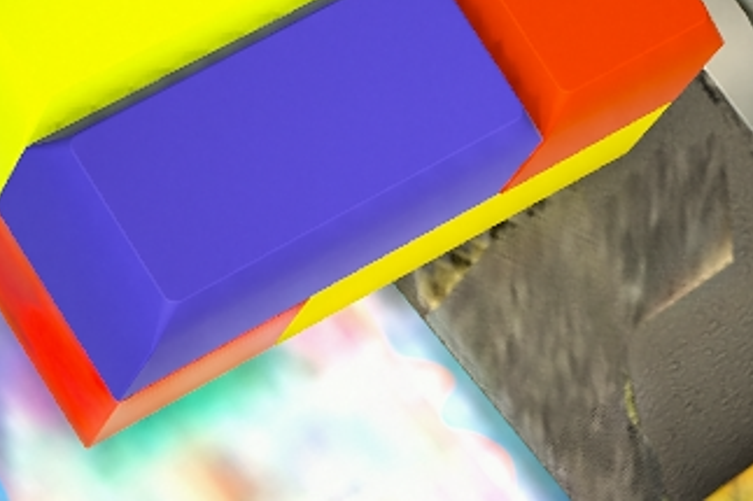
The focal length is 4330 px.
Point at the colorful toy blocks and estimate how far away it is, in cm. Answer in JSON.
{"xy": [61, 343], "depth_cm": 176.8}
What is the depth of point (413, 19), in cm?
175.8
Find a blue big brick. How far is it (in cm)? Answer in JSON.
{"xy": [222, 238], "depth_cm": 169.5}
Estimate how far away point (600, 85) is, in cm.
177.9
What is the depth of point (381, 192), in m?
1.73
